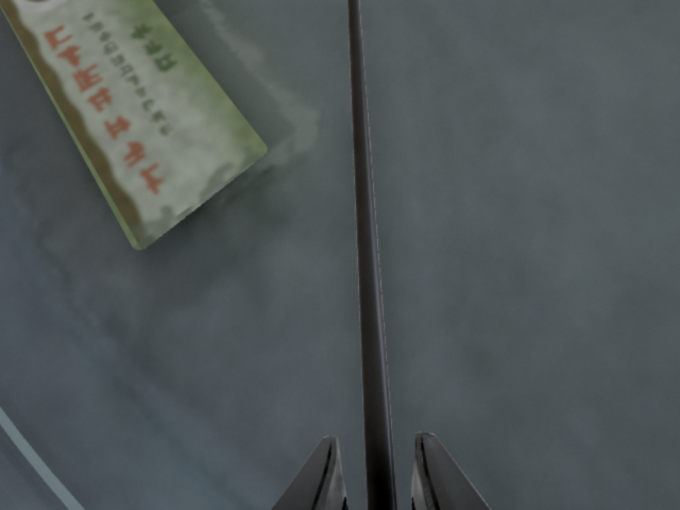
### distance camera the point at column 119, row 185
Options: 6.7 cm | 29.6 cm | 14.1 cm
14.1 cm

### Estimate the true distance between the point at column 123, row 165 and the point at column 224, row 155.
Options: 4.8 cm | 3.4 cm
3.4 cm

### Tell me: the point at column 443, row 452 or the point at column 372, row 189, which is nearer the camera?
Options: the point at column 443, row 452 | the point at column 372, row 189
the point at column 443, row 452

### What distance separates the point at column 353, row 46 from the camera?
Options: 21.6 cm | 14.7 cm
14.7 cm

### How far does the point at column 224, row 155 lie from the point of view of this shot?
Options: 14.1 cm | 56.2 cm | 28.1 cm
14.1 cm

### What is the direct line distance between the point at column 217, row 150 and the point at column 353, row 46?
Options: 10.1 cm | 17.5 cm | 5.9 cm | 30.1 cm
5.9 cm

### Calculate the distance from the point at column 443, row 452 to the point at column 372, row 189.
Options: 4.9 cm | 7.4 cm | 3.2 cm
7.4 cm

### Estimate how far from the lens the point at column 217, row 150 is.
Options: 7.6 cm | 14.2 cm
14.2 cm

